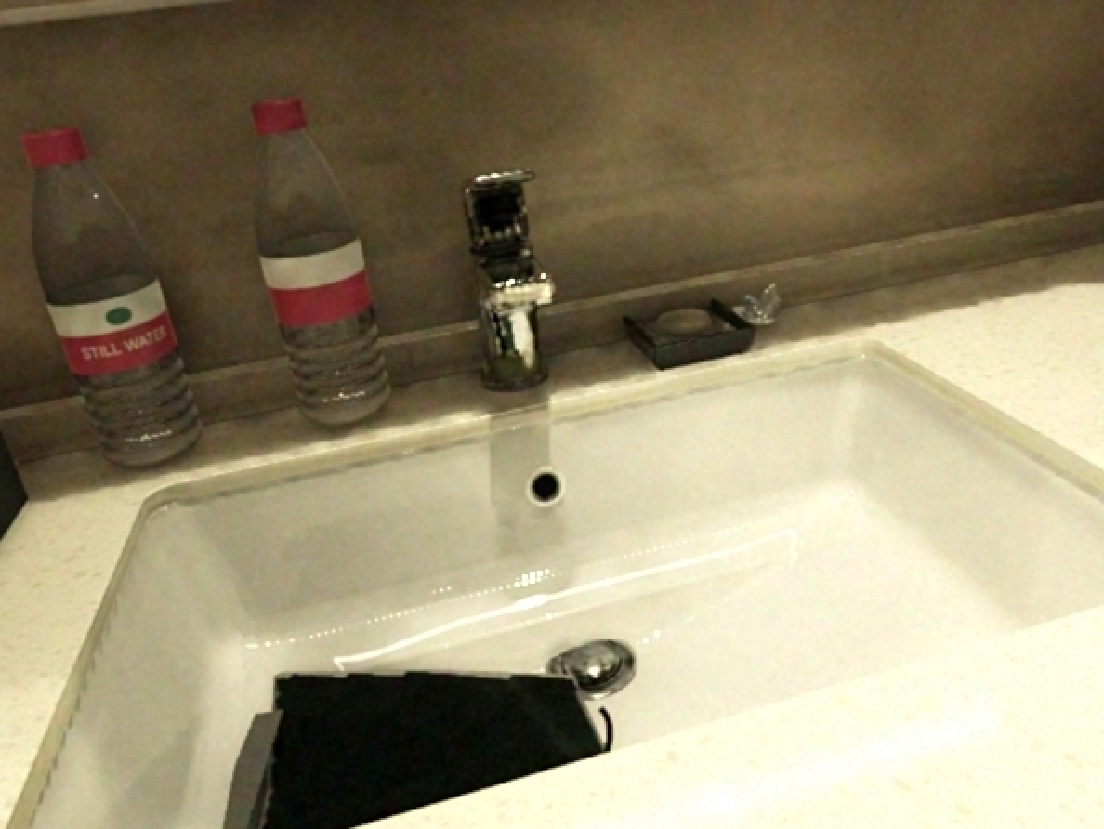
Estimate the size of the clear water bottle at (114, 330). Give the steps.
Actual span ≈ 19.3 cm
Opposite edges: (59, 163), (160, 466)
Apparent span = sqrt((160 - 59)^2 + (466 - 163)^2) = 319 px
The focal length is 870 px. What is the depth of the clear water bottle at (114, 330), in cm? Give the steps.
Depth = focal length * actual span / apparent span = 870 * 19.3 / 319 = 52.6 cm
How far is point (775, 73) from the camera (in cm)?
66.5
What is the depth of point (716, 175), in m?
0.681
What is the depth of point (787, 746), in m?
0.307
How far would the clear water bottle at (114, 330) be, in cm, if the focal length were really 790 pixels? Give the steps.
Depth = focal length * actual span / apparent span = 790 * 19.3 / 319 = 47.8 cm
